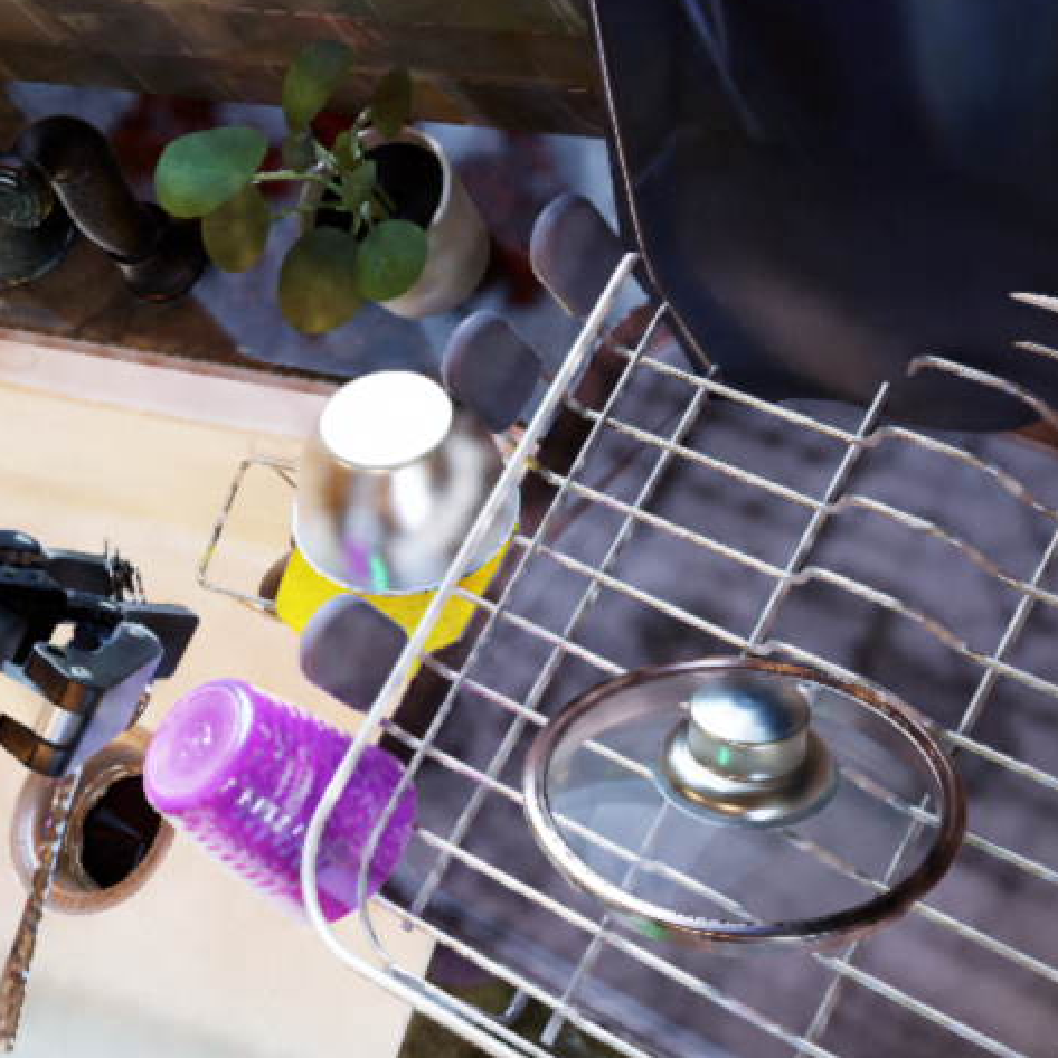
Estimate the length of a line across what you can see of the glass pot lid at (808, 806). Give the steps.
True size ≈ 15.4 cm
Opposite edges: (523, 806), (968, 806)
Size in pixels = 968 - 523 = 445 px
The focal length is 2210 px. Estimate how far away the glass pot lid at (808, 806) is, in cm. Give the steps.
Depth = focal length * true size / size in pixels = 2210 * 15.4 / 445 = 76.5 cm
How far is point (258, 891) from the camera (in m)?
0.844
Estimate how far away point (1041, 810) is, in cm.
81.8
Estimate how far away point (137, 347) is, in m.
1.096
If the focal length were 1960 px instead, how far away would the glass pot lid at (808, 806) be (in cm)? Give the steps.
Depth = focal length * true size / size in pixels = 1960 * 15.4 / 445 = 67.8 cm
